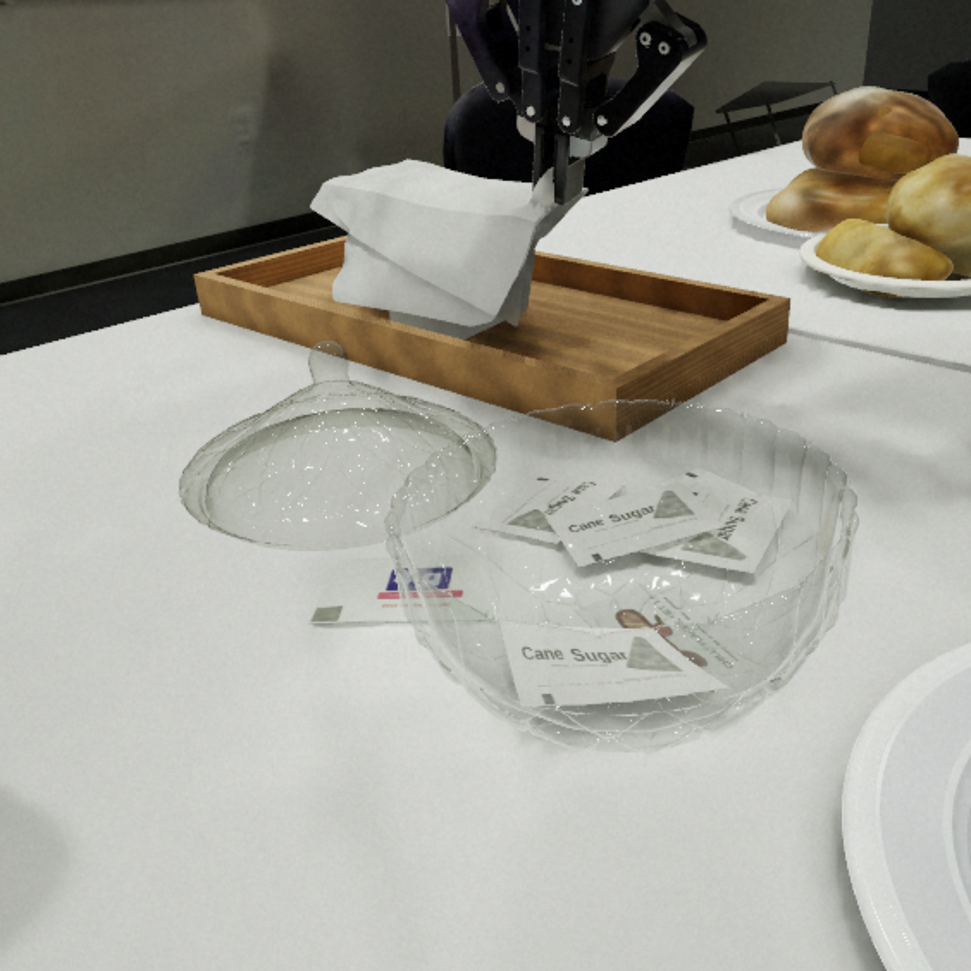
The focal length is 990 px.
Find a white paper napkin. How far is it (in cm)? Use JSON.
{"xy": [457, 247], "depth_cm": 50.6}
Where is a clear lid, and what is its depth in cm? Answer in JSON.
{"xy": [329, 479], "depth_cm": 35.2}
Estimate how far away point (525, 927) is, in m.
0.21
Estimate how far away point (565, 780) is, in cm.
25.0
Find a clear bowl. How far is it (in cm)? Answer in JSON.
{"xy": [500, 532], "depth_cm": 31.2}
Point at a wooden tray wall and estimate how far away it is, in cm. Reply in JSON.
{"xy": [505, 377], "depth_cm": 45.6}
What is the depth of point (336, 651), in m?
0.30
